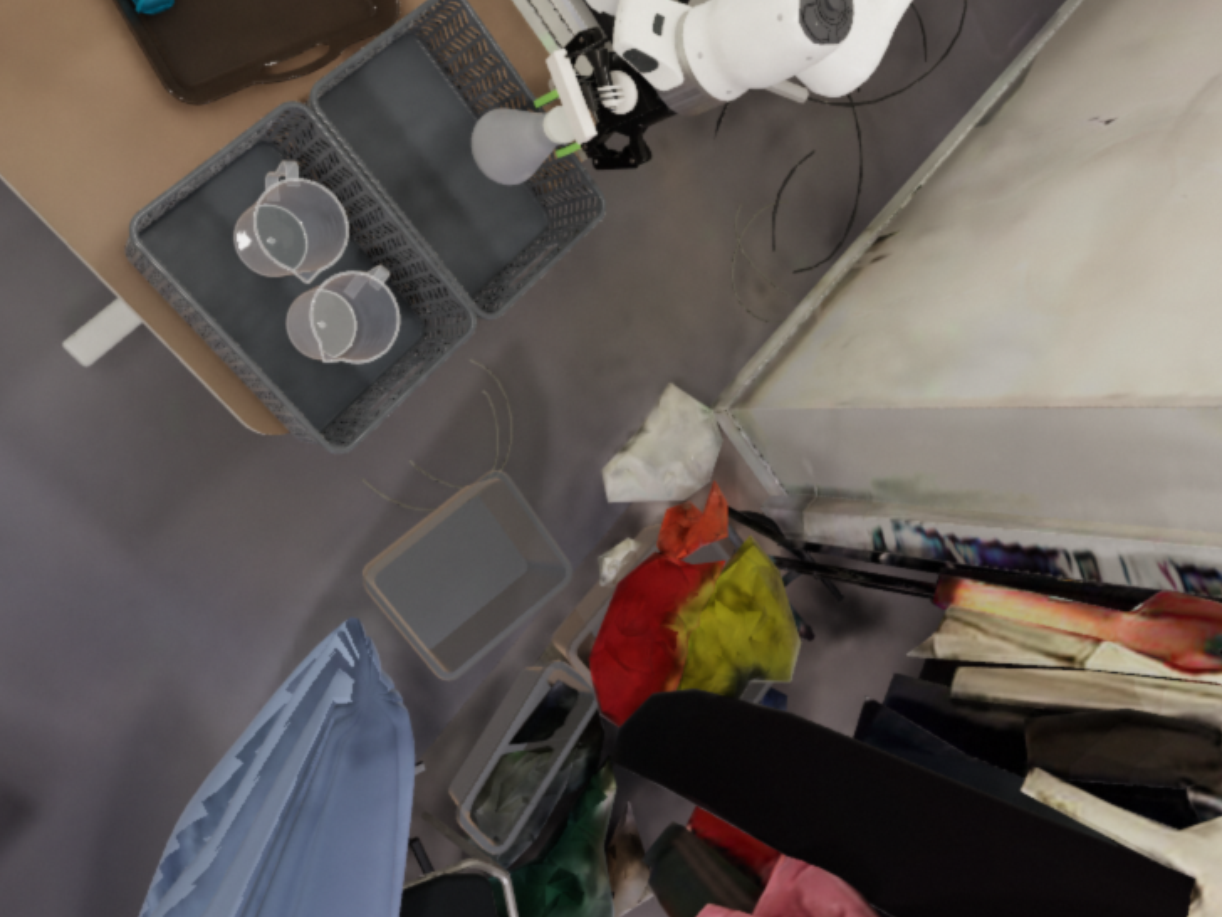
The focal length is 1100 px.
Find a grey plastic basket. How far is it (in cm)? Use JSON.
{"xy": [240, 308], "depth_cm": 119.2}
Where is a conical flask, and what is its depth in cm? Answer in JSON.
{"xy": [526, 141], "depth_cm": 116.6}
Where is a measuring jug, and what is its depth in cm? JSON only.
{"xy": [297, 235], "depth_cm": 122.4}
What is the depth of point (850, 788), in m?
1.656
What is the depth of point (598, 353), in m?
2.488
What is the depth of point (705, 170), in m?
2.657
